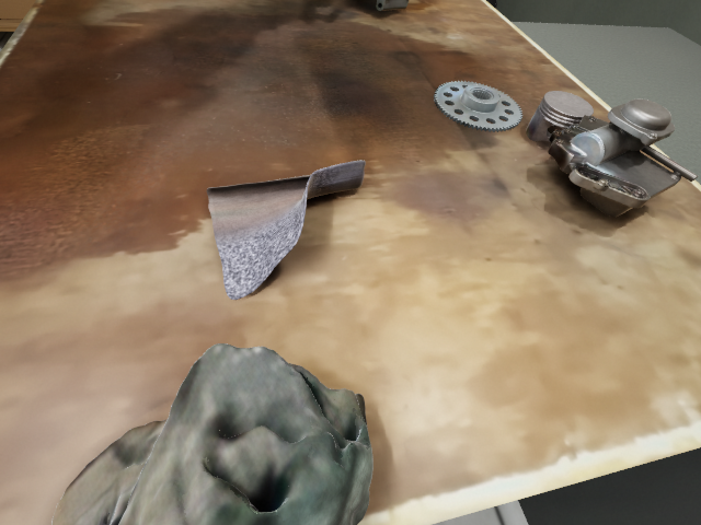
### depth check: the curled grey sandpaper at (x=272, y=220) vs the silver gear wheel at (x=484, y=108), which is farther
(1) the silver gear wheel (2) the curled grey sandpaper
1

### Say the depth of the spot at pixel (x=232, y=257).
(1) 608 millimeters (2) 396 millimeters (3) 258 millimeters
3

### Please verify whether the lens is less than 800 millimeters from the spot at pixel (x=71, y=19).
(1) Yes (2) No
1

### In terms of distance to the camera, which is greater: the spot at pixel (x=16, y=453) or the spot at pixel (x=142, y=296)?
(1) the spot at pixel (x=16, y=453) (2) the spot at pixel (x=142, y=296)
2

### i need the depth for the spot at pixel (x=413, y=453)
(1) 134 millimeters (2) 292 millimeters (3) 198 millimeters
3

